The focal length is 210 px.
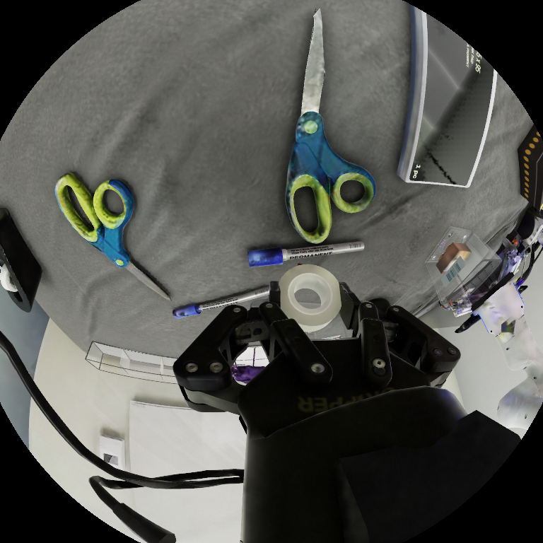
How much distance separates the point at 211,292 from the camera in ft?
0.90

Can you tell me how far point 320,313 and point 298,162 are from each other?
0.11 meters

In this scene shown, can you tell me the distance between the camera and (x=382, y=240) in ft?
0.76

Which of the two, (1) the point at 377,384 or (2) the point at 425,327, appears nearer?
(1) the point at 377,384

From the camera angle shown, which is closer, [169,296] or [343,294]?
[343,294]

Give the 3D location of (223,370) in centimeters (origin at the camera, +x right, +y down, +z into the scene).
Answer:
(-1.9, 3.8, 7.2)

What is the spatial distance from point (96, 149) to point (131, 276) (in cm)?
16.6

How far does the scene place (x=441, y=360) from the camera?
2.71 inches

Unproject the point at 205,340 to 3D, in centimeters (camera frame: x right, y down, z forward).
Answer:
(-3.0, 3.1, 8.8)

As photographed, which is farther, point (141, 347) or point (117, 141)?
point (141, 347)

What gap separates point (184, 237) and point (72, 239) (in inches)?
5.97

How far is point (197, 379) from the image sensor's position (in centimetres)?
6.7

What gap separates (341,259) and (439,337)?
17.7 cm

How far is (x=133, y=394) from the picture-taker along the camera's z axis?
0.47 meters

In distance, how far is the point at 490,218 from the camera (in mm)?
214

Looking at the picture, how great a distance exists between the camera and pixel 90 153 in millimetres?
106

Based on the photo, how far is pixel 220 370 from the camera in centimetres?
7.1
